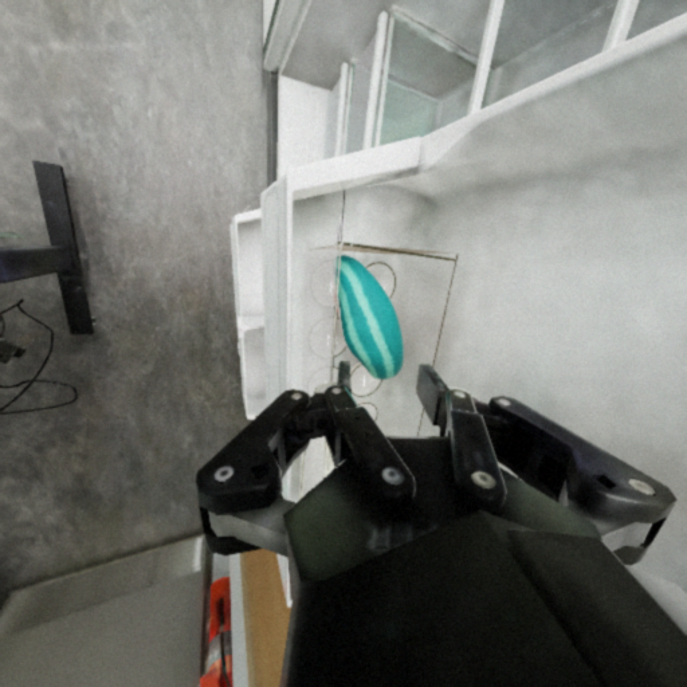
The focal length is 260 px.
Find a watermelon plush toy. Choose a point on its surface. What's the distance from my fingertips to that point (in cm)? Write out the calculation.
Where the fingertips would meet: at (383, 375), depth ≈ 17.4 cm
Watermelon plush toy: at (371, 340), depth ≈ 20.9 cm
Ahead = object depth − fingertip depth = 20.9 − 17.4 = 3.5 cm
Right of the fingertips ≈ -0.4 cm
Down from the fingertips ≈ -2.4 cm
Distance = √(ahead² + right² + down²) = √(3.5² + (-0.4)² + (-2.4)²) = 4.3 cm
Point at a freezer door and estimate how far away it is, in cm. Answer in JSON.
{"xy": [274, 50], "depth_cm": 89.6}
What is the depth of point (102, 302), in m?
1.139
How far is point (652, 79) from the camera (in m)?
0.087
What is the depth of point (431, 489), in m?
0.076
